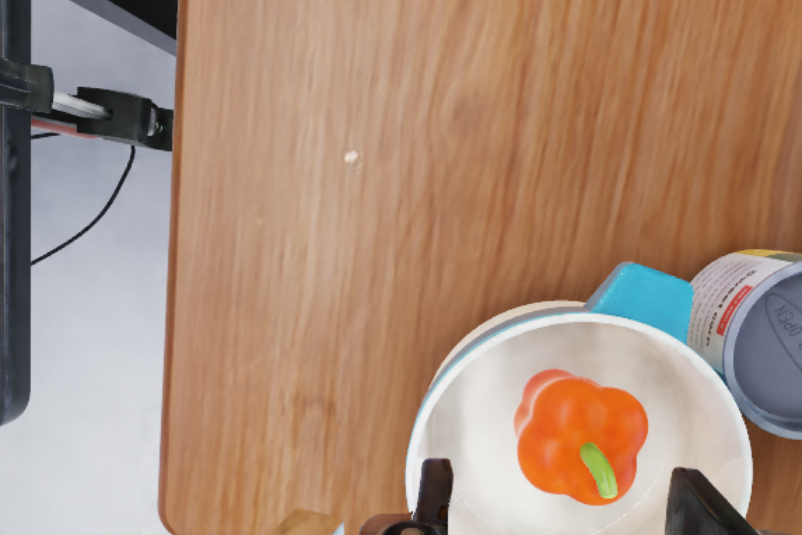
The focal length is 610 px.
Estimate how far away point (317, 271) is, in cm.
26.9
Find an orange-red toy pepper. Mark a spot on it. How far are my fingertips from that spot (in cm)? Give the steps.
Where the fingertips would meet: pixel (556, 490), depth ≈ 16.8 cm
Orange-red toy pepper: pixel (564, 418), depth ≈ 21.8 cm
Ahead = object depth − fingertip depth = 21.8 − 16.8 = 5.0 cm
Right of the fingertips ≈ 1.3 cm
Down from the fingertips ≈ -1.4 cm
Distance = √(ahead² + right² + down²) = √(5.0² + 1.3² + (-1.4)²) = 5.4 cm
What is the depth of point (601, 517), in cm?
28.4
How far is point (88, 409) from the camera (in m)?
1.08
